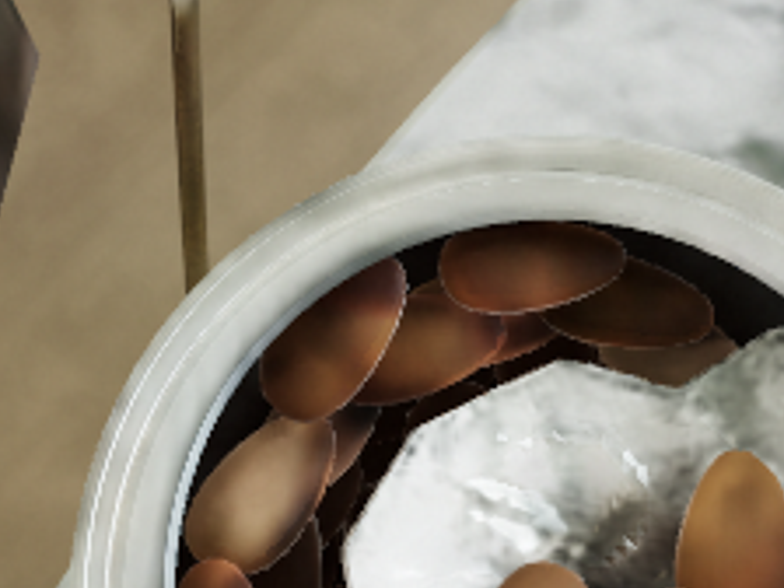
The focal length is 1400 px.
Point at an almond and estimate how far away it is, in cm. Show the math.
Location: (288, 488)
Opposite edges: (228, 455), (304, 531)
Size in pixels = √((304 − 228)² + (531 − 455)²) = 107 px
Actual size ≈ 1.1 cm
Distance from the camera = focal length × actual size ÷ size in pixels = 1400 × 1.1 ÷ 107 = 14.4 cm
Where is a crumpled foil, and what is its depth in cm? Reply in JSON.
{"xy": [421, 547], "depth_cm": 13.6}
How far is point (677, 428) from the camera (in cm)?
14.5
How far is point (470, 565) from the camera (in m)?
0.138
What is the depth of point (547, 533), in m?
0.144
